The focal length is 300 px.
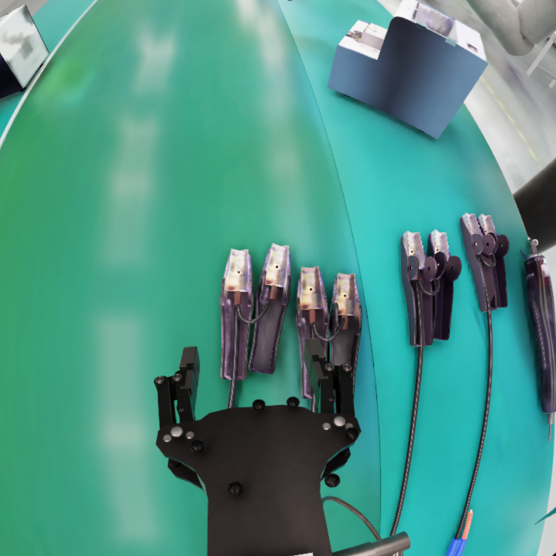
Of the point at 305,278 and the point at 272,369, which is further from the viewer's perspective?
the point at 305,278

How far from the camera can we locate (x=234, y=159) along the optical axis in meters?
0.32

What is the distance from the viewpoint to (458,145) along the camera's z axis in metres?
0.37

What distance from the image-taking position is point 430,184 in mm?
336

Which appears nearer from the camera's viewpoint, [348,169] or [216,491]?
[216,491]

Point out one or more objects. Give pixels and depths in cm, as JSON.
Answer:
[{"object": "dark electric screwdriver", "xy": [533, 266], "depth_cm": 28.7}, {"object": "screw feeder box", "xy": [416, 75], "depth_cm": 27.8}, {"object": "dark purple cable clamp", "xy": [231, 319], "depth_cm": 26.6}]

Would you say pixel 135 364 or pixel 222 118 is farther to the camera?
pixel 222 118

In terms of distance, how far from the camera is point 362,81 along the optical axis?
1.062 ft

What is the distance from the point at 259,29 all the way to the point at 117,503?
0.74m

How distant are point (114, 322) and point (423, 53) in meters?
0.44

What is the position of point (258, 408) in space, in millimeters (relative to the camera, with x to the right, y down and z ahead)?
(-8, 58, 124)

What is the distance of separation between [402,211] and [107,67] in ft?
1.75

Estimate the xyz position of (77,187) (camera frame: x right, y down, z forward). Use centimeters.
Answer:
(-24.3, -11.3, 29.8)

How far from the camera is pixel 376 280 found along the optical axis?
0.29 metres

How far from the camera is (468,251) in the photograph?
0.30m

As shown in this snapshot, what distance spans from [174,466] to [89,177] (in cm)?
33.9

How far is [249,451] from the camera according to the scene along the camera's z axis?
108 millimetres

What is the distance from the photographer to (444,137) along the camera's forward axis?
0.37m
